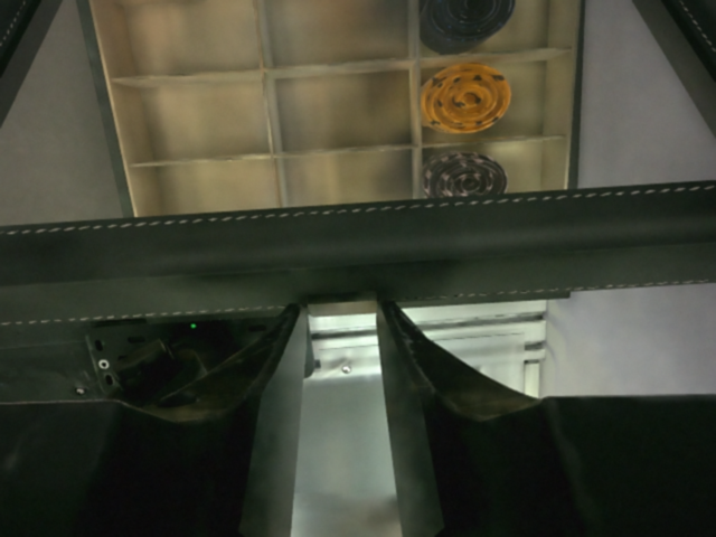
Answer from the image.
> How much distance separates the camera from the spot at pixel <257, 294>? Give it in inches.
roughly 5.8 in
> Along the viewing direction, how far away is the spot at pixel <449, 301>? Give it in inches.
roughly 13.7 in
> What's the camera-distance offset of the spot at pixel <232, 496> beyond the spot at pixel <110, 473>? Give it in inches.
roughly 1.2 in
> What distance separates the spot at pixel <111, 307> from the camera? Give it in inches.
roughly 5.9 in
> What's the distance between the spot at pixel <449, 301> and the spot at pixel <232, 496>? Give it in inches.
roughly 11.7 in
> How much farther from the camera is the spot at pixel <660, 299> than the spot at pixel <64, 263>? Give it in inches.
roughly 4.2 in
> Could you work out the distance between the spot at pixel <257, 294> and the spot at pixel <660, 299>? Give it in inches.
roughly 8.8 in
